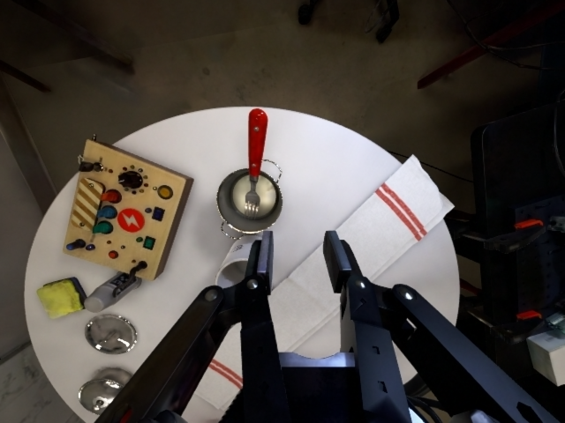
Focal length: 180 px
What's the camera's distance to the yellow sponge near (69, 288)? Tell me briefly.
Its depth is about 12.5 inches.
What's the camera's distance to the wooden busy board near (145, 218)? Tell me briefly.
Its depth is about 11.3 inches.
What's the camera's distance to the white towel near (374, 219)? Tell me briefly.
Its depth is about 13.3 inches.
